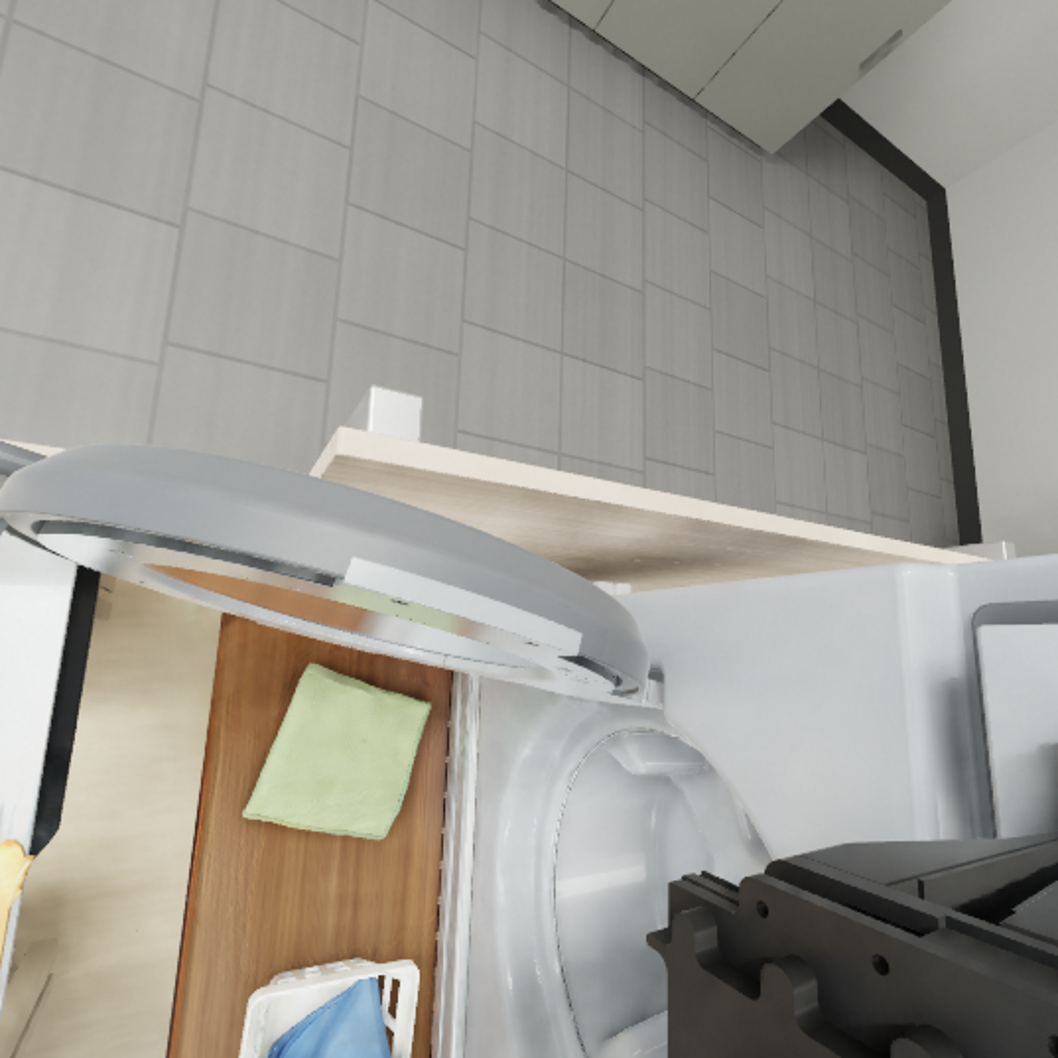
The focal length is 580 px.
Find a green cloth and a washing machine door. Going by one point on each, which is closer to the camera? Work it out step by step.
Green cloth: pixel (375, 739), depth ≈ 44.1 cm
Washing machine door: pixel (71, 499), depth ≈ 14.1 cm
Compare the depths: 14.1 < 44.1
Closer: washing machine door
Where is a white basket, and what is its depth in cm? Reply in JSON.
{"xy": [286, 988], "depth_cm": 34.5}
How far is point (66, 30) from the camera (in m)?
1.134
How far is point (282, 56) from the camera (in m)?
1.357
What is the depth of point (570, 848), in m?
0.416
